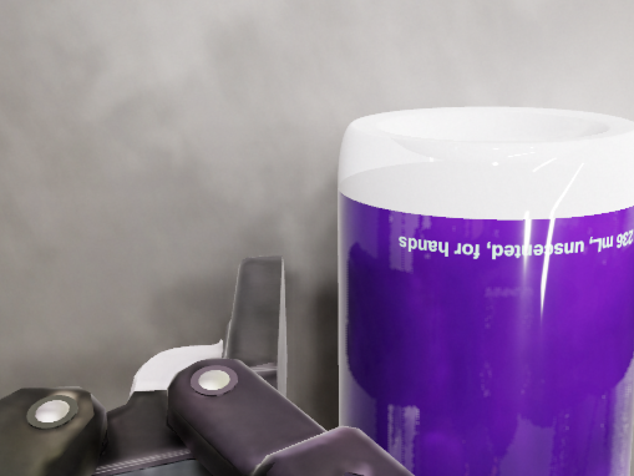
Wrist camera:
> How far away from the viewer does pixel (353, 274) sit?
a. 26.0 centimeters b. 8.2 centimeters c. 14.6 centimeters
c
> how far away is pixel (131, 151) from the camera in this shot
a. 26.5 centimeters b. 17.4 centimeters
b
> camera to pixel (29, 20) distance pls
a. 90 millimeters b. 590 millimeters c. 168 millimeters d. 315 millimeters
c
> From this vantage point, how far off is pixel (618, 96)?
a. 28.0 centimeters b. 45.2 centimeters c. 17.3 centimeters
c
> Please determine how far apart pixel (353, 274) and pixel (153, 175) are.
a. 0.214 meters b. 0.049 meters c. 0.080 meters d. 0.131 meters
b
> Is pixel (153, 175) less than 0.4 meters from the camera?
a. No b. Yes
b
